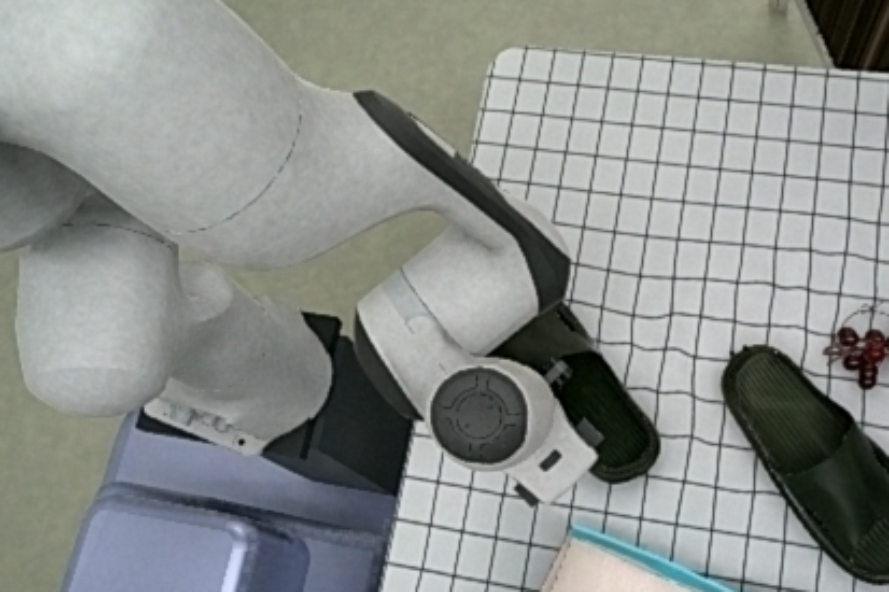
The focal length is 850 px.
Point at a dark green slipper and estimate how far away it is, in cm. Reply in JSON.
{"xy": [756, 379], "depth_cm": 93.0}
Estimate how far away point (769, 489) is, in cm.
91.6
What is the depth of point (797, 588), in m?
0.885
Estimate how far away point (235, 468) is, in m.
1.353
